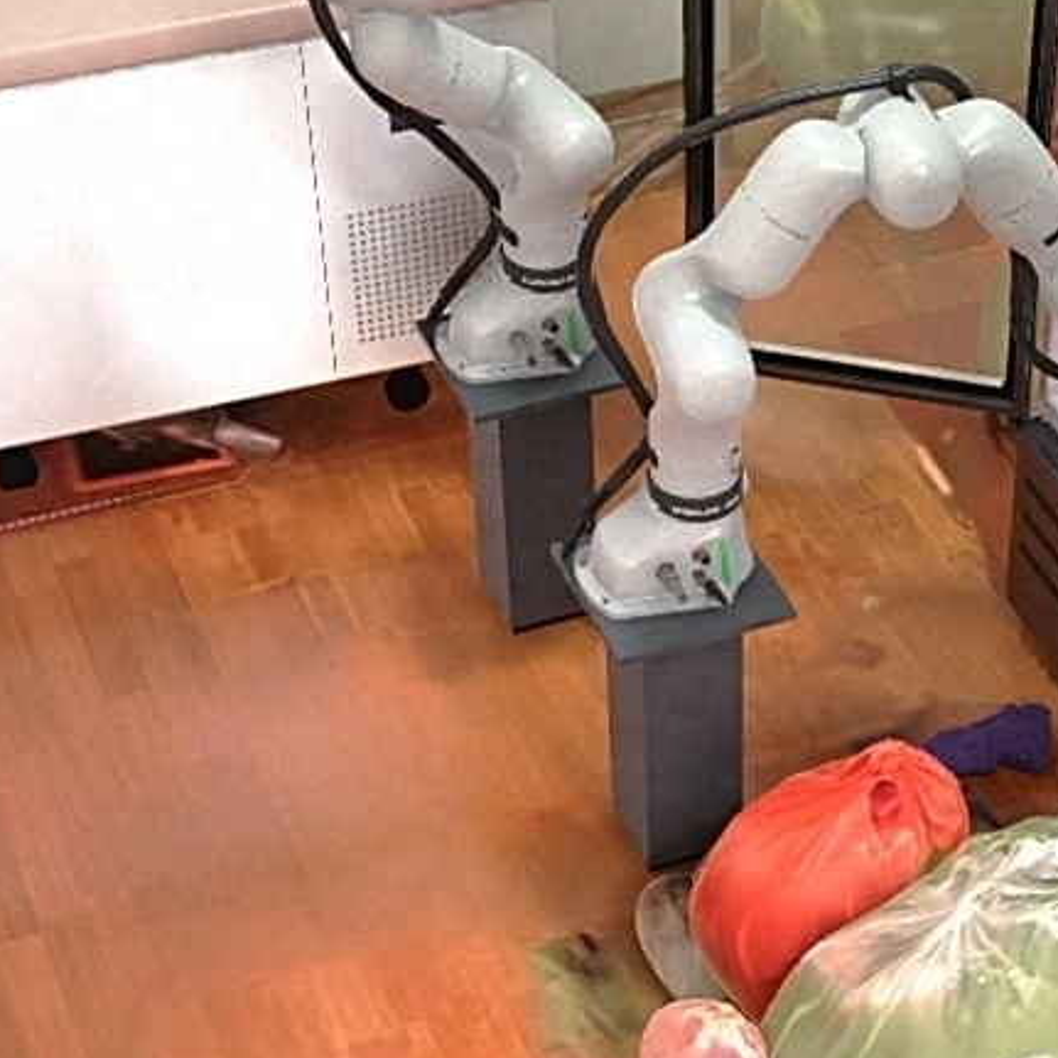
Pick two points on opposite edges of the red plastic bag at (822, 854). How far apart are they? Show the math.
Real size ≈ 37.1 cm
Edges: (704, 959), (932, 757)
Size in pixels = sqrt((932 - 704)^2 + (959 - 757)^2) = 305 px
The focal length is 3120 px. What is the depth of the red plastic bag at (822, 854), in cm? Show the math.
Depth = focal length * real size / size in pixels = 3120 * 37.1 / 305 = 379.5 cm
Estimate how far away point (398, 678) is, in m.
4.42
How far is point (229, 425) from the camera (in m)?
4.76
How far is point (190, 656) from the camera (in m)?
4.44
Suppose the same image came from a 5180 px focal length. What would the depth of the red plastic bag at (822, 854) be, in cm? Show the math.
Depth = focal length * real size / size in pixels = 5180 * 37.1 / 305 = 630.1 cm
